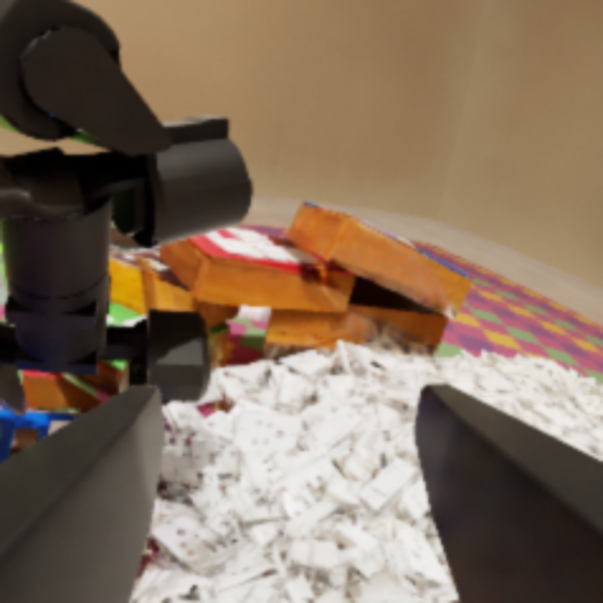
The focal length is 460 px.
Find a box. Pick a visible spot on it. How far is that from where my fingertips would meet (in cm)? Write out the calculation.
Where the fingertips would meet: pixel (291, 416), depth ≈ 7.3 cm
Box: pixel (361, 247), depth ≈ 47.3 cm
Forward = object depth − fingertip depth = 47.3 − 7.3 = 40.0 cm
Right of the fingertips ≈ 9.5 cm
Down from the fingertips ≈ -8.2 cm
Total distance = √(forward² + right² + down²) = √(40.0² + 9.5² + (-8.2)²) = 41.9 cm
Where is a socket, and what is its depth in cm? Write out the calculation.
Location: (285, 434)
Opposite edges: (236, 430), (298, 439)
Size in pixels = √((298 − 236)² + (439 − 430)²) = 63 px
Actual size ≈ 5.5 cm
Distance from the camera = focal length × actual size / size in pixels = 460 × 5.5 / 63 = 40.2 cm
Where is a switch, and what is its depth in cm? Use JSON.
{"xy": [335, 426], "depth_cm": 39.4}
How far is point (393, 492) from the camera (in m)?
0.330
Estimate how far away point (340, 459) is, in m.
0.372
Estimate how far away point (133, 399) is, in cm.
6.3
